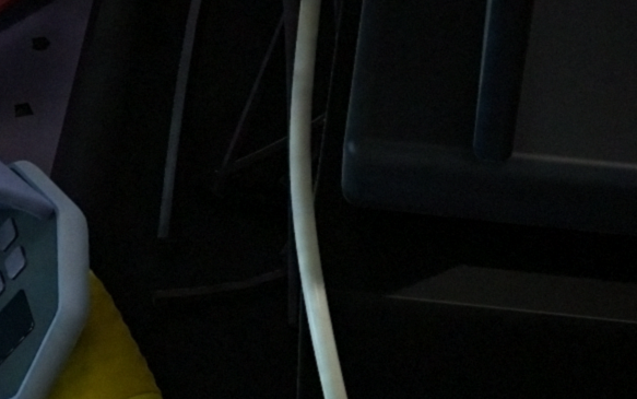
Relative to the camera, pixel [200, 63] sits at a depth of 75.2 cm.
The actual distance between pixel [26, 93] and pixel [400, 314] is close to 18.5 cm.
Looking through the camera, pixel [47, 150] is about 71.6 cm away.
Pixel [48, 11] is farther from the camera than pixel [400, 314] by 16.0 cm.
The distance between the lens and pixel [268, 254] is 71.1 cm.
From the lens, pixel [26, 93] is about 72.8 cm away.
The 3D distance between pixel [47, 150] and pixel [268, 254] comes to 7.0 cm.
